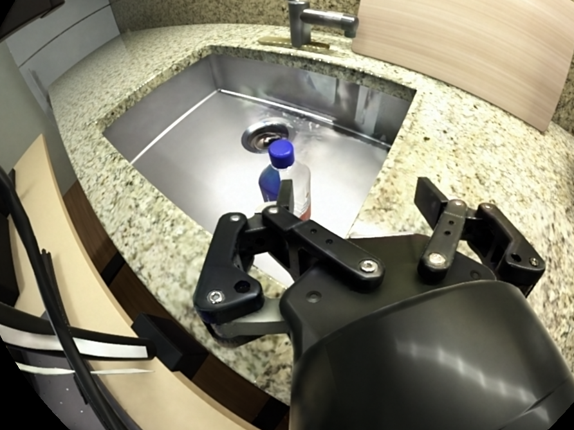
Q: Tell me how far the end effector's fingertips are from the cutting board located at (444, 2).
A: The cutting board located at (444, 2) is 43 centimeters away.
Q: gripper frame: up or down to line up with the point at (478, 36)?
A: To aim directly at the point at (478, 36), the end effector must shift, in its own frame, up.
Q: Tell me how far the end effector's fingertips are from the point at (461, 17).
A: The point at (461, 17) is 42 centimeters away.
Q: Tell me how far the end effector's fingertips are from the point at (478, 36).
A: The point at (478, 36) is 42 centimeters away.
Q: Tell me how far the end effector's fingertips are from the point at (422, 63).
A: The point at (422, 63) is 38 centimeters away.
